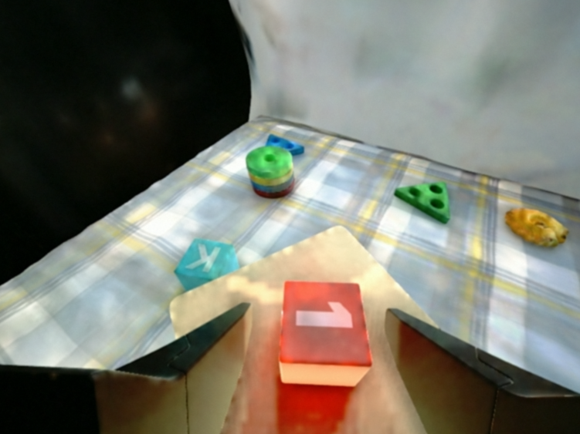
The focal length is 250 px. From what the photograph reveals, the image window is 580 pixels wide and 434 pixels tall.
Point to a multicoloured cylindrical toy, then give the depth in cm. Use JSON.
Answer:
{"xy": [271, 182], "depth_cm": 23.5}

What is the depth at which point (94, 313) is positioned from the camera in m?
0.171

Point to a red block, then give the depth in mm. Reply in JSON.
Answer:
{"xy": [336, 336], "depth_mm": 84}

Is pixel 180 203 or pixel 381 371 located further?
pixel 180 203

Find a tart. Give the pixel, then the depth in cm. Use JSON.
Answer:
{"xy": [538, 227], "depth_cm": 20.9}

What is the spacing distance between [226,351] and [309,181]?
0.213 metres

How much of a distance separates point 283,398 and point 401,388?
47 mm

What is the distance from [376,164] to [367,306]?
20.7 centimetres

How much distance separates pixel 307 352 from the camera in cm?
8.1

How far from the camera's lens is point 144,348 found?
0.512 ft

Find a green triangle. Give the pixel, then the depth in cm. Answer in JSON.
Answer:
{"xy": [429, 200], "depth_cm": 23.5}

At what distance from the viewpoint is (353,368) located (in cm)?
8.1

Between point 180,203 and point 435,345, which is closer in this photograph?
point 435,345

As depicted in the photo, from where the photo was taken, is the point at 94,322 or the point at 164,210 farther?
the point at 164,210

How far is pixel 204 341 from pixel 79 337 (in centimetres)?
15.0

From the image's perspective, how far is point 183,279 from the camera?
163 mm

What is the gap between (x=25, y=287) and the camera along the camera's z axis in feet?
0.603

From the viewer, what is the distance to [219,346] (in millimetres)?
69

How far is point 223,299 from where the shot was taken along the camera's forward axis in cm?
12.6

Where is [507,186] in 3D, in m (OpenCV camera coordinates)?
(0.225, -0.032, 0.261)

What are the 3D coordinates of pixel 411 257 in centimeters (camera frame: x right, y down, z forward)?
(9.7, 3.2, 20.2)
